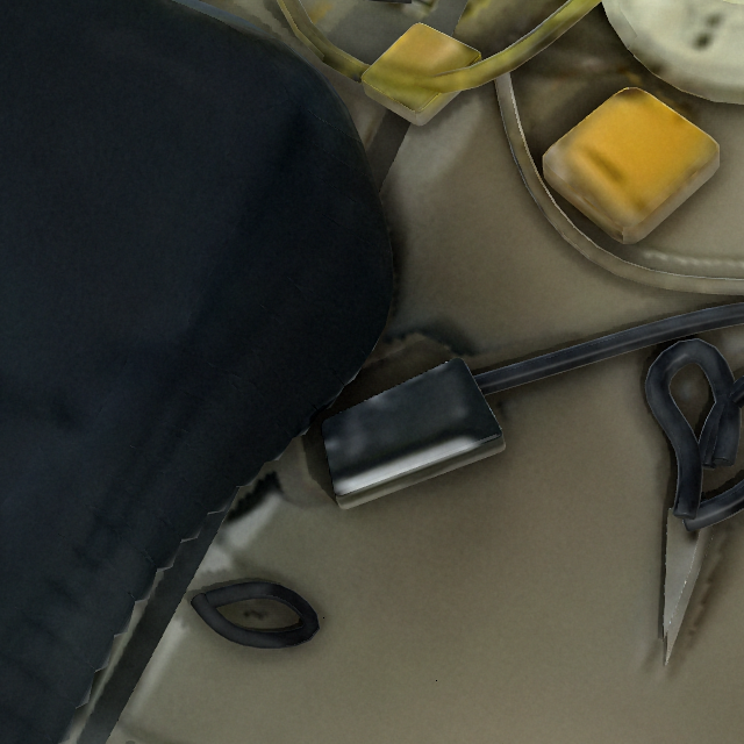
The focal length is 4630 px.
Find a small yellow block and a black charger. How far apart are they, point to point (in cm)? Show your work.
Small yellow block: pixel (639, 180), depth ≈ 167.0 cm
Black charger: pixel (381, 448), depth ≈ 164.9 cm
Offset across the image ≈ 13.3 cm
Depth offset = 167.0 - 164.9 = 2.1 cm
Total distance = √(offset across the image² + depth offset²) = √(13.3² + 2.1²) = 13.5 cm
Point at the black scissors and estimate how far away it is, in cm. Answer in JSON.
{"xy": [686, 553], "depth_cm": 165.7}
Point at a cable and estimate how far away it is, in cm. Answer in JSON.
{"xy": [679, 281], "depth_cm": 167.9}
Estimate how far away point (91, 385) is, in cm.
160.1
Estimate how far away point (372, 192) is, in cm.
168.1
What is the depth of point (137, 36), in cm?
167.1
